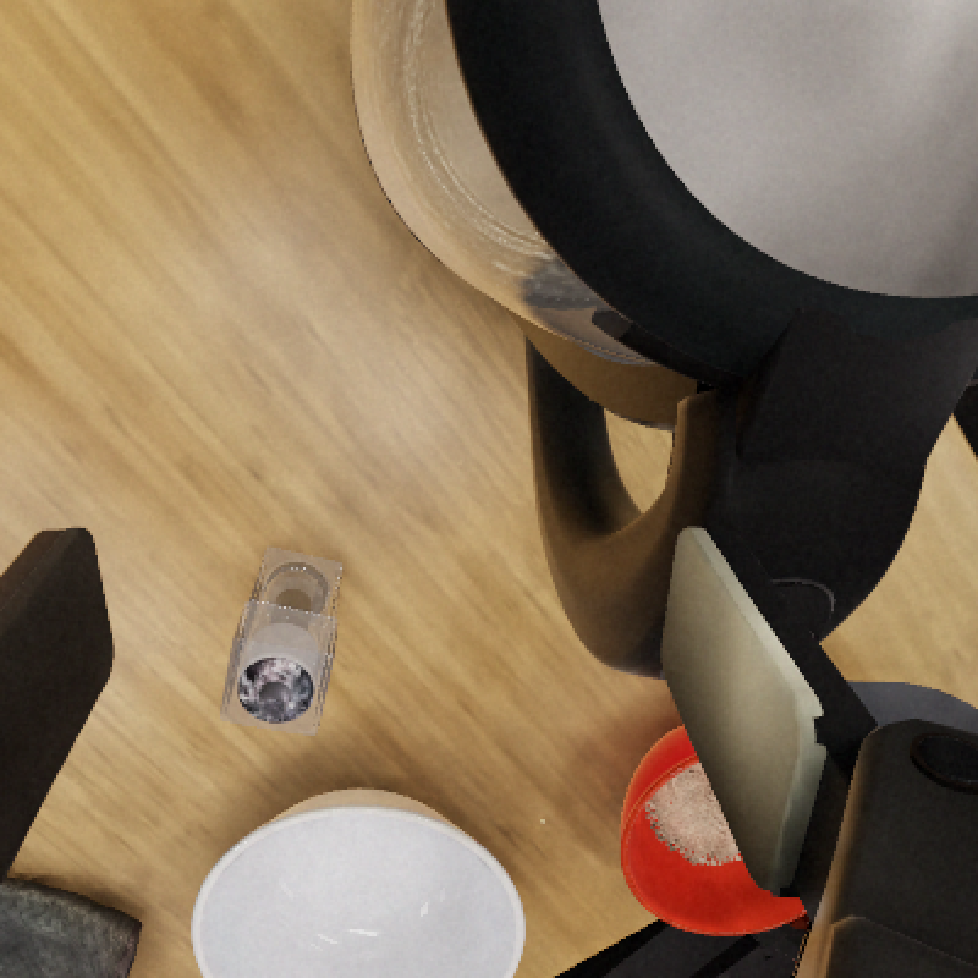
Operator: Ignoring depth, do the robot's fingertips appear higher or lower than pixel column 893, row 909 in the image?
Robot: higher
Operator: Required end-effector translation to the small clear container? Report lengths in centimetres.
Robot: left: 3.9; down: 12.4; forward: 17.3
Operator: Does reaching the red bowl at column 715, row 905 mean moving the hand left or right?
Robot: right
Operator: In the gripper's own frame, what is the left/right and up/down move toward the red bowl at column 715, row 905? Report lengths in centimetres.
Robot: right: 14.9; down: 29.3
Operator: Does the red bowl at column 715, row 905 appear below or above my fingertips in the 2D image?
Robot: below
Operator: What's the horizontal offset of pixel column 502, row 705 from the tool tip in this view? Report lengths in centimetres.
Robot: right: 4.8
